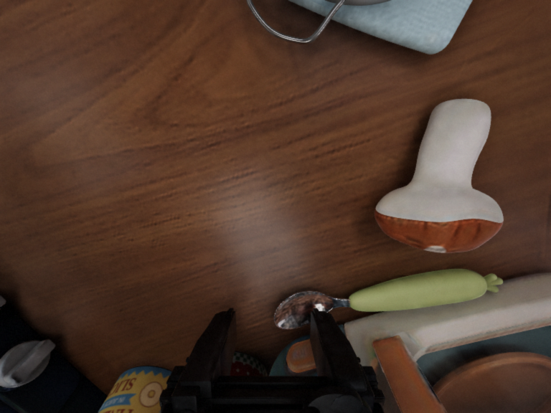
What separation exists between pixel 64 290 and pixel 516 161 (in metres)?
0.309

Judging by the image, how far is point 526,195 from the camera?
131mm

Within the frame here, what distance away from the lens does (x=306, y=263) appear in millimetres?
149

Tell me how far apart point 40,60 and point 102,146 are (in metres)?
0.044

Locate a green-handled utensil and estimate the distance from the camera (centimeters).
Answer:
[292, 307], 15.4 centimeters

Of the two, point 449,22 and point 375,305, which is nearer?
point 449,22

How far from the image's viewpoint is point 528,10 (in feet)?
0.321

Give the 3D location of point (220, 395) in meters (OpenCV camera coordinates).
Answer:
(-0.024, 0.084, 0.095)

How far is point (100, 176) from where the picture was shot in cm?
12.5

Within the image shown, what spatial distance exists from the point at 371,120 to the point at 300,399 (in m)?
0.139

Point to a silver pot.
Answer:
(277, 33)

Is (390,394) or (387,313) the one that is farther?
(387,313)

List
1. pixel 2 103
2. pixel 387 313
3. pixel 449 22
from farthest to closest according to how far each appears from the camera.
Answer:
pixel 387 313, pixel 2 103, pixel 449 22

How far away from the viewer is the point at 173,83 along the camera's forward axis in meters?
0.108

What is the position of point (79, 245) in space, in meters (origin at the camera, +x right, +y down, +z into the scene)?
(-0.131, 0.026, 0.142)

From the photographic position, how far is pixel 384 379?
0.413 feet

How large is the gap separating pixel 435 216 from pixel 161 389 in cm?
23.5

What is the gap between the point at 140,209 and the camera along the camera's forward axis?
0.133m

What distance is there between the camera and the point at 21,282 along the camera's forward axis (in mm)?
153
